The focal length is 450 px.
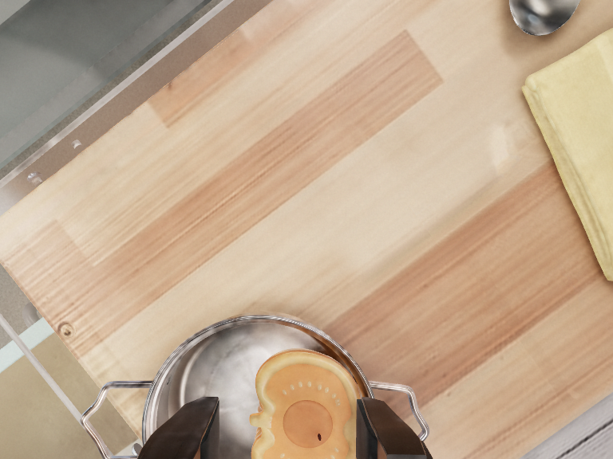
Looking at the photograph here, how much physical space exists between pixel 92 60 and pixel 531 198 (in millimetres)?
492

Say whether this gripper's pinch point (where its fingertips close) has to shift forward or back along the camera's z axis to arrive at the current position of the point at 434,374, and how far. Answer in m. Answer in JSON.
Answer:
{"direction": "forward", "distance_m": 0.046}

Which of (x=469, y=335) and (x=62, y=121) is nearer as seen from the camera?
(x=469, y=335)

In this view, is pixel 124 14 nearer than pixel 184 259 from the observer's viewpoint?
No

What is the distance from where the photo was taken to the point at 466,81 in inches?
8.27

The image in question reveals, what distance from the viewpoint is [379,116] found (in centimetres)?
21.0

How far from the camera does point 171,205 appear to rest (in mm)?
209

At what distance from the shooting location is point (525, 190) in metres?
0.214

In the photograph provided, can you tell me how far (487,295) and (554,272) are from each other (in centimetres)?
3.3

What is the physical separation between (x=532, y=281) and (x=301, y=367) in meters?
0.119

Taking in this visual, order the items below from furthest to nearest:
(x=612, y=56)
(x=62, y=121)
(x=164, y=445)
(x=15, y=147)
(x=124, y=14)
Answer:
(x=62, y=121) → (x=15, y=147) → (x=124, y=14) → (x=612, y=56) → (x=164, y=445)

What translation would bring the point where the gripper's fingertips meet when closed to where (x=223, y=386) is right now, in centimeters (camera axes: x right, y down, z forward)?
(-3.3, 0.1, 4.1)

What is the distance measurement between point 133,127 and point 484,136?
0.164 m

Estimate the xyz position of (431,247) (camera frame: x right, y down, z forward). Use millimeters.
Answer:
(59, 8, 213)

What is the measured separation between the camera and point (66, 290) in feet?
0.686

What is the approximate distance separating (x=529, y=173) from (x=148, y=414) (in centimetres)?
20.1

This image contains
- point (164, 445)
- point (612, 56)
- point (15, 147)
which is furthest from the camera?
point (15, 147)

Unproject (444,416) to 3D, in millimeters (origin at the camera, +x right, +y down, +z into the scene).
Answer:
(67, 90, 218)

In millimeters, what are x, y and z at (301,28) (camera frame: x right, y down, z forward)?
(-2, -93, 207)

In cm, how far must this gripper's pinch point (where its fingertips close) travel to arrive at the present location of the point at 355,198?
10.2

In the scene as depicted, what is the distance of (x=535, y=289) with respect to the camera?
0.216 meters

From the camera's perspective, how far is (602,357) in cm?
21.9

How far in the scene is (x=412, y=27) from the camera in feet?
0.683

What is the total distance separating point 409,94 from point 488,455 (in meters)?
0.177

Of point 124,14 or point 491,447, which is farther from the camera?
point 124,14

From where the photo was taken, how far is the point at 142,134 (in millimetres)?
207

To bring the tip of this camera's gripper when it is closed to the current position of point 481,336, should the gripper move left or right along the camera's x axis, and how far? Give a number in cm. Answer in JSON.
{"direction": "right", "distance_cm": 9.1}
